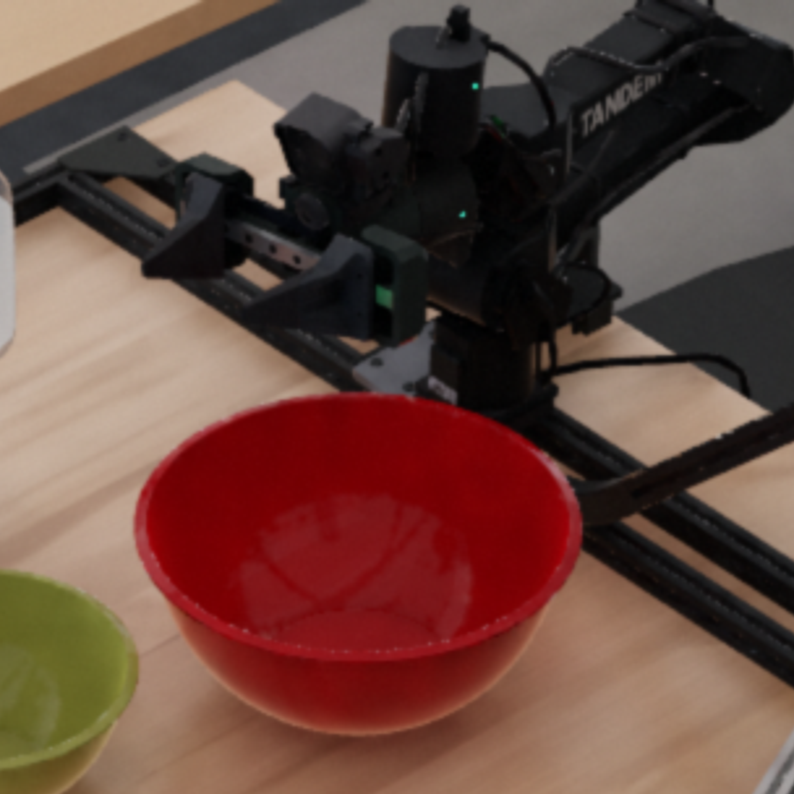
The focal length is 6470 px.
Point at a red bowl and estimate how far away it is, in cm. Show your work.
Position in the image: (442, 510)
Edges: (141, 562), (573, 562)
Apparent size = 573 − 141 = 432 px
Actual size ≈ 24.6 cm
Distance from the camera = focal length × actual size / apparent size = 6470 × 24.6 / 432 = 368.4 cm
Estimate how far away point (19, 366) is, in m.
4.041
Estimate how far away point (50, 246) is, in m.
4.146
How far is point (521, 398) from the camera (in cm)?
392.9
